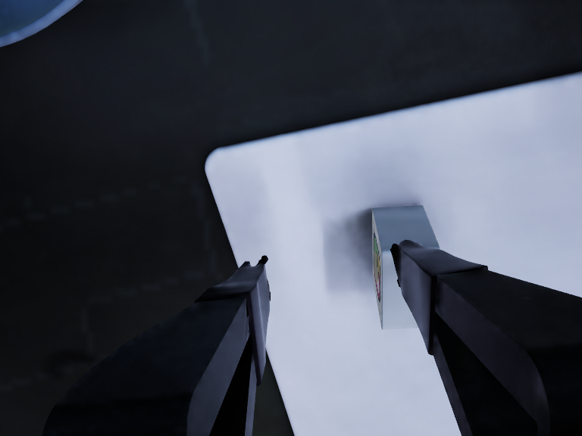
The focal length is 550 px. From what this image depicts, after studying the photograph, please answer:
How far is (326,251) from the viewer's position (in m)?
0.240

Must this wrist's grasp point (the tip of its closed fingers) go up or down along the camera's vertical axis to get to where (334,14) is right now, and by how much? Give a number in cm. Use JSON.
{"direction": "up", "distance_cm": 8.5}

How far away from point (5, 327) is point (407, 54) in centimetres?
22.1

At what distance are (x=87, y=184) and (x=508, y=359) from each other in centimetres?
19.4

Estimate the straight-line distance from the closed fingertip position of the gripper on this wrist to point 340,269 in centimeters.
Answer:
9.7

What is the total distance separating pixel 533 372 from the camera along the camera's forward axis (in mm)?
73

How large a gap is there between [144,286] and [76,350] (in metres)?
0.053

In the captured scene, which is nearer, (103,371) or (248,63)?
(103,371)

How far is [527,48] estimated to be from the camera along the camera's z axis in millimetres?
204

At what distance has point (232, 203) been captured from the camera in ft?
0.753

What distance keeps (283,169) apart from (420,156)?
0.055 m

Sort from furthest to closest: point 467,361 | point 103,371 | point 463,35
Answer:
point 463,35 > point 467,361 > point 103,371

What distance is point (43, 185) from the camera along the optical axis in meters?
0.232

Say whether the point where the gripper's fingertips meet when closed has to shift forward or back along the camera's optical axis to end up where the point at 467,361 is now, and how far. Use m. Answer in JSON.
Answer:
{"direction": "back", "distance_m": 0.032}

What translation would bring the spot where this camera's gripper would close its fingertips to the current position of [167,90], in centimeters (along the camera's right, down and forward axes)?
(-5.8, -6.0, 6.4)

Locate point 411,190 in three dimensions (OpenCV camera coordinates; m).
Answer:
(0.050, -0.011, 0.226)

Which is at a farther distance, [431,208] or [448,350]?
[431,208]

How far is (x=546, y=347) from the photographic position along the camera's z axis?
7.5cm

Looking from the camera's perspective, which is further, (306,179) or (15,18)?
(306,179)

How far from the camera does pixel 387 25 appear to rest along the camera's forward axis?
0.658ft

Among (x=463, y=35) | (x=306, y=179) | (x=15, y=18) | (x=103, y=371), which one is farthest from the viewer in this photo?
(x=306, y=179)

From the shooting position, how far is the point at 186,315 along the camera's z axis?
11.3 centimetres

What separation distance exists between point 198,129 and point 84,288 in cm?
9.6

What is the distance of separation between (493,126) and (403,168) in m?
0.038

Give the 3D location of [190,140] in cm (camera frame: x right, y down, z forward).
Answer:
(-4.0, -3.1, 22.2)

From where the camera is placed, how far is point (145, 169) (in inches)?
9.00

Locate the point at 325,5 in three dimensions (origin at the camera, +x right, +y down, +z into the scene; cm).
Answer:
(1.3, -7.7, 19.8)
